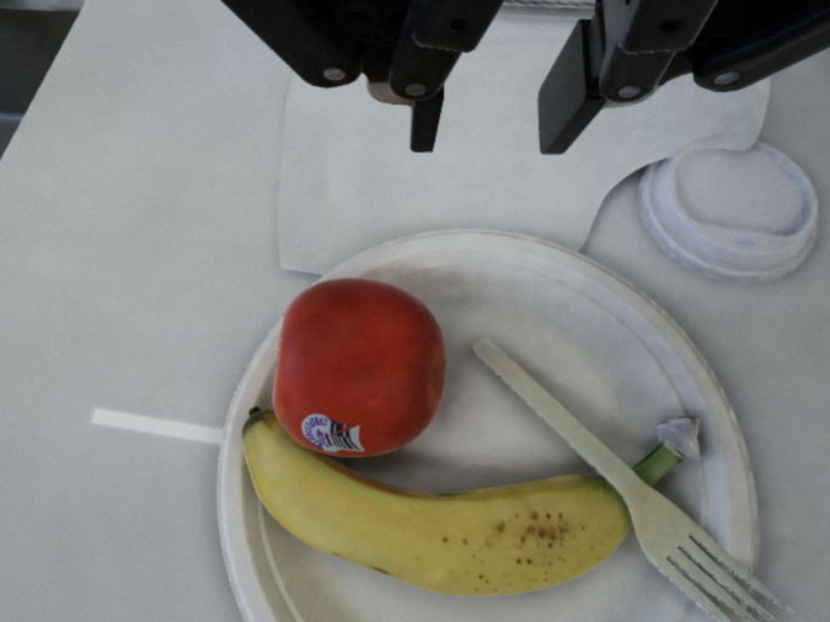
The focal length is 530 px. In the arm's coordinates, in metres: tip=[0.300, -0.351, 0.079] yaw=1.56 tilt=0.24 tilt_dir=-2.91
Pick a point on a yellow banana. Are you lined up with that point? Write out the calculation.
Yellow banana: pixel (423, 551)
Spot straight below the gripper: (461, 276)
Error right in the picture ≈ -0.021 m
Error up in the picture ≈ -0.125 m
Picture right, in the arm's axes = (cos(yaw), sin(yaw)) = (cos(1.56), sin(1.56)) = (0.011, 1.000)
Picture up, in the arm's axes = (-sin(yaw), cos(yaw)) = (-1.000, 0.011)
Move = error right × picture right + error up × picture up = -0.021 × (0.011, 1.000) + (-0.125) × (-1.000, 0.011) = (0.125, -0.022) m
Target = tip + move = (0.300, -0.351) + (0.125, -0.022) = (0.425, -0.373) m
Distance to move = √(0.125² + (-0.022)²) = 0.127 m
Lined up (within 0.02 m)? 0.127 ≥ 0.02, so no
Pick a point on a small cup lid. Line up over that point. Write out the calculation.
Small cup lid: pixel (721, 197)
Spot straight below the gripper: (461, 276)
Error right in the picture ≈ 0.140 m
Error up in the picture ≈ 0.044 m
Picture right, in the arm's axes = (cos(yaw), sin(yaw)) = (cos(1.56), sin(1.56)) = (0.011, 1.000)
Picture up, in the arm's axes = (-sin(yaw), cos(yaw)) = (-1.000, 0.011)
Move = error right × picture right + error up × picture up = 0.140 × (0.011, 1.000) + 0.044 × (-1.000, 0.011) = (-0.042, 0.140) m
Target = tip + move = (0.300, -0.351) + (-0.042, 0.140) = (0.258, -0.211) m
Distance to move = √((-0.042)² + 0.140²) = 0.146 m
Lined up to begin with (within 0.02 m)? 0.146 ≥ 0.02, so no
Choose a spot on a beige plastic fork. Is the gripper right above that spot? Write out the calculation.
Beige plastic fork: pixel (662, 539)
Spot straight below the gripper: (461, 276)
Error right in the picture ≈ 0.075 m
Error up in the picture ≈ -0.119 m
Picture right, in the arm's axes = (cos(yaw), sin(yaw)) = (cos(1.56), sin(1.56)) = (0.011, 1.000)
Picture up, in the arm's axes = (-sin(yaw), cos(yaw)) = (-1.000, 0.011)
Move = error right × picture right + error up × picture up = 0.075 × (0.011, 1.000) + (-0.119) × (-1.000, 0.011) = (0.120, 0.074) m
Target = tip + move = (0.300, -0.351) + (0.120, 0.074) = (0.420, -0.277) m
Distance to move = √(0.120² + 0.074²) = 0.141 m
Lined up (within 0.02 m)? 0.141 ≥ 0.02, so no
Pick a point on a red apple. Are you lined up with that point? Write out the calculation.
Red apple: pixel (359, 333)
Spot straight below the gripper: (461, 276)
Error right in the picture ≈ -0.044 m
Error up in the picture ≈ -0.050 m
Picture right, in the arm's axes = (cos(yaw), sin(yaw)) = (cos(1.56), sin(1.56)) = (0.011, 1.000)
Picture up, in the arm's axes = (-sin(yaw), cos(yaw)) = (-1.000, 0.011)
Move = error right × picture right + error up × picture up = -0.044 × (0.011, 1.000) + (-0.050) × (-1.000, 0.011) = (0.050, -0.045) m
Target = tip + move = (0.300, -0.351) + (0.050, -0.045) = (0.350, -0.396) m
Distance to move = √(0.050² + (-0.045)²) = 0.067 m
Lined up (within 0.02 m)? 0.067 ≥ 0.02, so no
